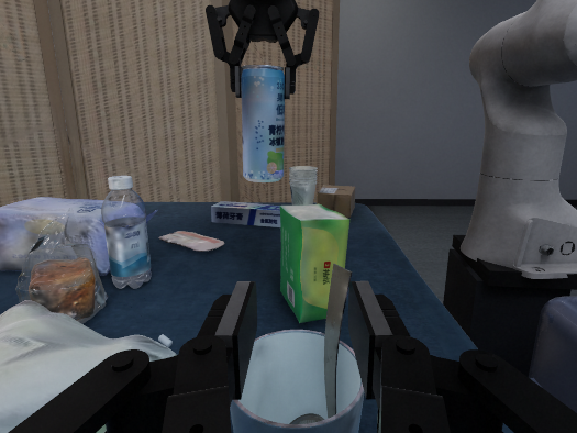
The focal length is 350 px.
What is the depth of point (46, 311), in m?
0.386
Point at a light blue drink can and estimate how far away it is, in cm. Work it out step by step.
Position in the image: (270, 99)
Edge pixels: (262, 64), (262, 182)
Size in the image = 182 − 64 = 118 px
Physical size ≈ 14.3 cm
Distance from the camera = focal length × physical size / size in the image = 350 × 14.3 / 118 = 42.4 cm
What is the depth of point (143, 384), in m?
0.085
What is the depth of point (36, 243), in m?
0.442
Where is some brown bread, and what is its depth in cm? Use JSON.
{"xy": [51, 266], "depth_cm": 42.4}
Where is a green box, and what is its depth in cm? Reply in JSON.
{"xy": [302, 273], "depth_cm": 41.3}
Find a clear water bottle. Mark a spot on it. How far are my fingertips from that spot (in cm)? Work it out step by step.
Where the fingertips would meet: pixel (302, 312), depth ≈ 13.2 cm
Clear water bottle: pixel (132, 256), depth ≈ 50.0 cm
Ahead = object depth − fingertip depth = 50.0 − 13.2 = 36.8 cm
Right of the fingertips ≈ -24.1 cm
Down from the fingertips ≈ 3.3 cm
Total distance = √(ahead² + right² + down²) = √(36.8² + (-24.1)² + 3.3²) = 44.1 cm
